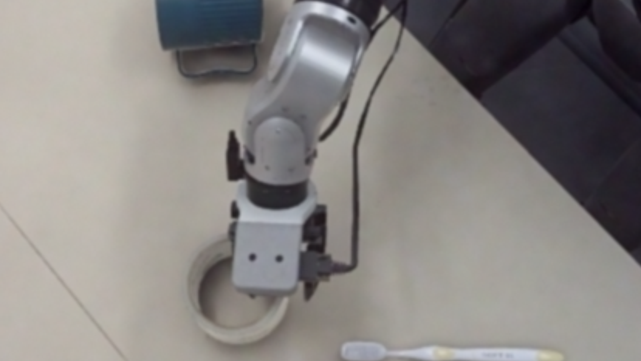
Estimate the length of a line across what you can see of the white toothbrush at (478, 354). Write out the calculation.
Physical size ≈ 18.8 cm
Edge pixels: (342, 351), (563, 357)
Size in pixels = √((563 − 342)² + (357 − 351)²) = 221 px
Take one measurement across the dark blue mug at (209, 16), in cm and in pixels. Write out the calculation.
Physical size ≈ 9.4 cm
Edge pixels: (156, 19), (262, 15)
Size in pixels = √((262 − 156)² + (19 − 15)²) = 106 px
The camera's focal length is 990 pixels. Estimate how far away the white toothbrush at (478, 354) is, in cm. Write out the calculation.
Distance = focal length × physical size ÷ size in pixels = 990 × 18.8 ÷ 221 = 84.2 cm
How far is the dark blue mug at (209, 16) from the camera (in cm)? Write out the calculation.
Distance = focal length × physical size ÷ size in pixels = 990 × 9.4 ÷ 106 = 87.8 cm
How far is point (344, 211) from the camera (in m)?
0.902
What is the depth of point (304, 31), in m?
0.676
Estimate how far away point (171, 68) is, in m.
0.946
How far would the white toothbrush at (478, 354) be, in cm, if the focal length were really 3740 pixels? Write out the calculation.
Distance = focal length × physical size ÷ size in pixels = 3740 × 18.8 ÷ 221 = 318.2 cm
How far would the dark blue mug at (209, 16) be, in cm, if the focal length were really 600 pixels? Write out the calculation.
Distance = focal length × physical size ÷ size in pixels = 600 × 9.4 ÷ 106 = 53.2 cm
